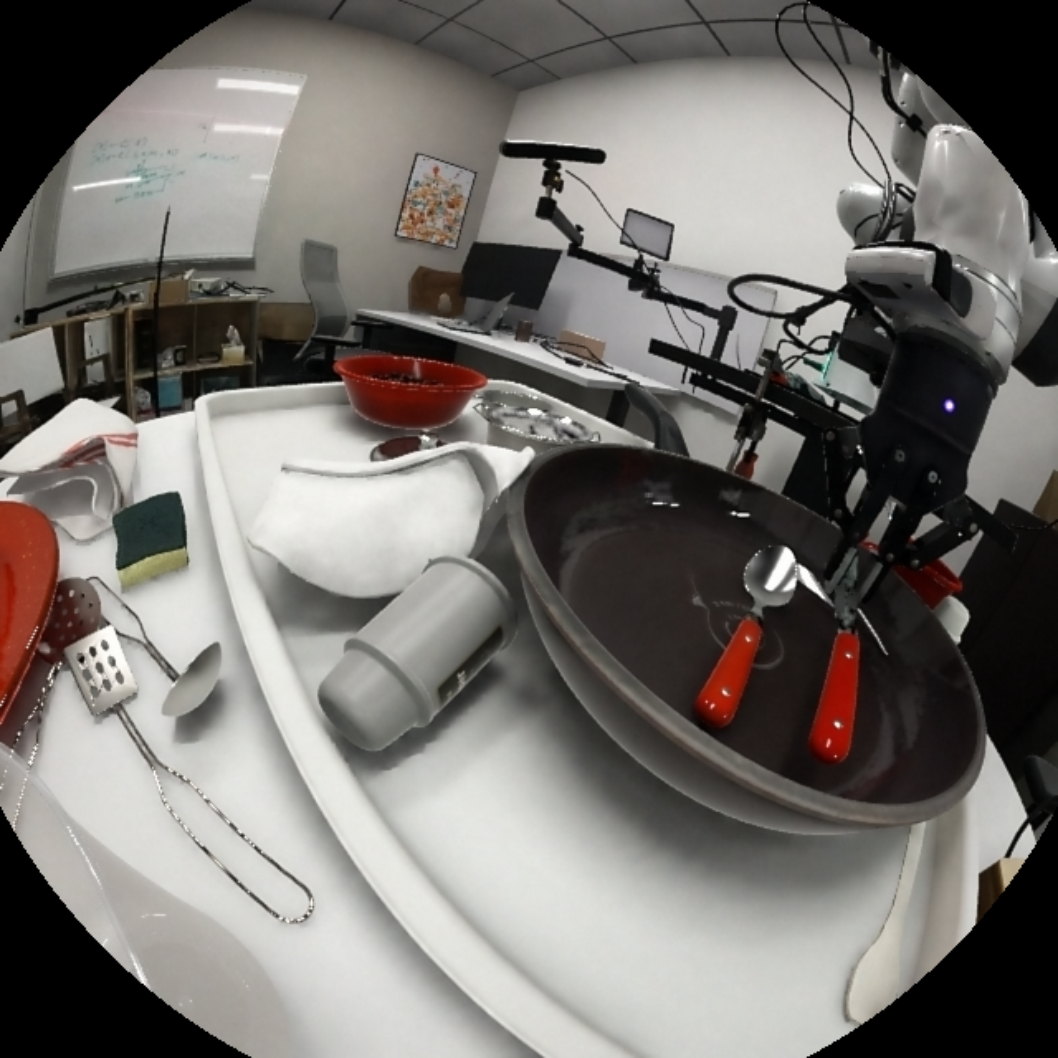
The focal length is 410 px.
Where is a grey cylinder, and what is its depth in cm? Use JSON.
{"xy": [371, 681], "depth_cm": 10.8}
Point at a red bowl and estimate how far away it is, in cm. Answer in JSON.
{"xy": [364, 397], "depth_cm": 34.8}
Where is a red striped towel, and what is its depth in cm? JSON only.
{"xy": [93, 465], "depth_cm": 16.8}
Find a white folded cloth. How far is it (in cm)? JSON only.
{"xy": [419, 491], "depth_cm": 19.1}
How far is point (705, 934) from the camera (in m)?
0.077
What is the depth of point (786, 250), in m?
1.169
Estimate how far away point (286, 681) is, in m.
0.106
